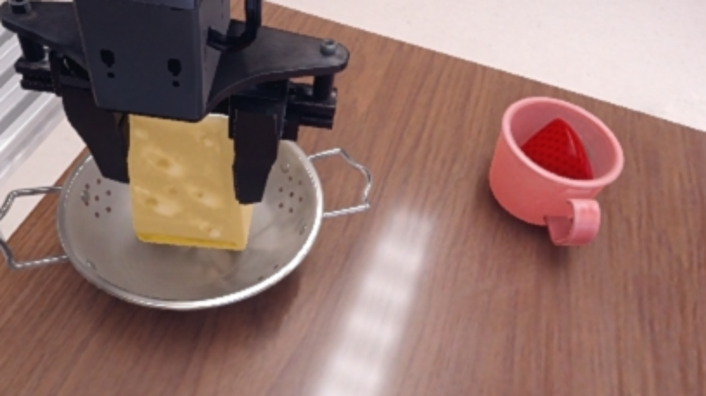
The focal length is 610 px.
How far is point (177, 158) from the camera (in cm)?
21.4
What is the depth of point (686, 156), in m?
0.37
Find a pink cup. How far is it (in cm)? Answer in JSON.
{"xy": [563, 201], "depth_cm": 28.7}
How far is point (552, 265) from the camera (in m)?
0.30
